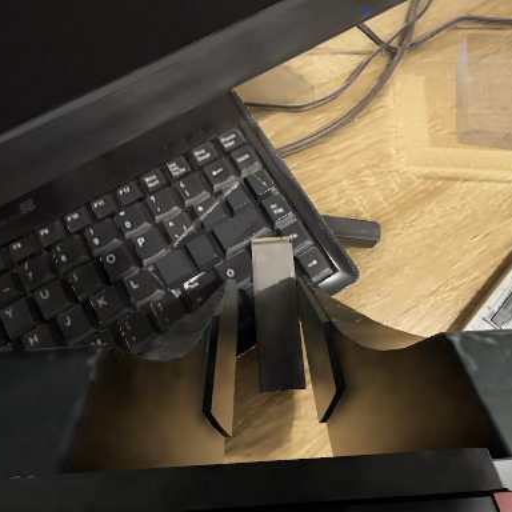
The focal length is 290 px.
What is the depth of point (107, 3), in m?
0.069
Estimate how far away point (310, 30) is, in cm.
9.9
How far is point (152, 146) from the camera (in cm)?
17.3
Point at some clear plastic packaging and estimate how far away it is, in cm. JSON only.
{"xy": [491, 96], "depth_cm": 22.0}
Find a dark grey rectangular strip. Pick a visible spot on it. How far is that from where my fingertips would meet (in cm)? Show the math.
Where the fingertips would meet: at (265, 275), depth ≈ 14.2 cm
Dark grey rectangular strip: at (287, 339), depth ≈ 14.6 cm
Forward = object depth − fingertip depth = 14.6 − 14.2 = 0.4 cm
Right of the fingertips ≈ 1.1 cm
Down from the fingertips ≈ 3.3 cm
Total distance = √(forward² + right² + down²) = √(0.4² + 1.1² + 3.3²) = 3.5 cm
